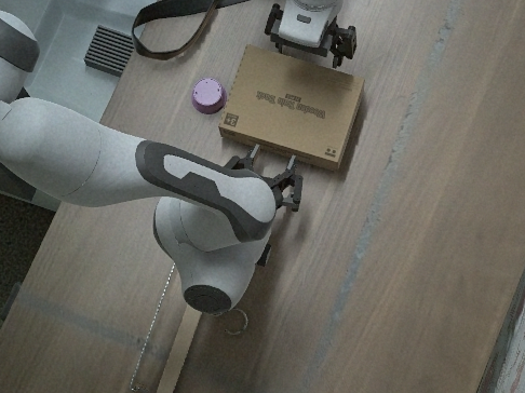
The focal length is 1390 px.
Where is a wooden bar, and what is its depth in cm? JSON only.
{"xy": [193, 314], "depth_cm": 217.8}
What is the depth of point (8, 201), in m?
3.129
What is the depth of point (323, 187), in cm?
224.5
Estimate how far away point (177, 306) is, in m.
2.200
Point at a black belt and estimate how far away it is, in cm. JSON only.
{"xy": [218, 0], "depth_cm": 231.9}
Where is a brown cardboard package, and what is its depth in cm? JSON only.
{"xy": [315, 99], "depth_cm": 221.8}
